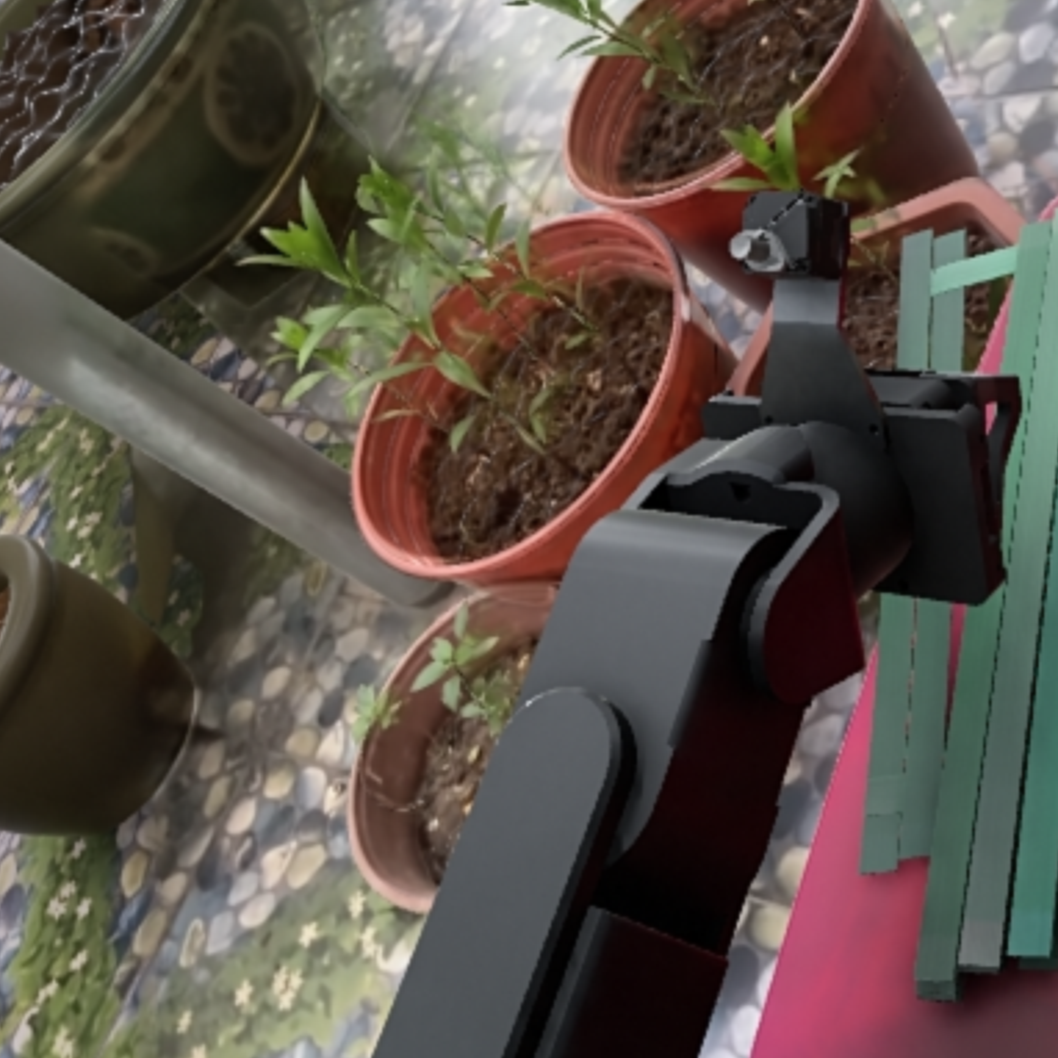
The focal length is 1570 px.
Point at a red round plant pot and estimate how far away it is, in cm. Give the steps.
Pixel: (566, 361)
Endpoints: (351, 462), (599, 210)
Apparent size = sqrt((599 - 351)^2 + (462 - 210)^2) = 354 px
Physical size: about 31.3 cm
Depth = focal length * physical size / apparent size = 1570 * 31.3 / 354 = 138.8 cm
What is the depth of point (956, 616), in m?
0.638
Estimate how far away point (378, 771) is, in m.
1.300
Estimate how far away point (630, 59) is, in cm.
153.9
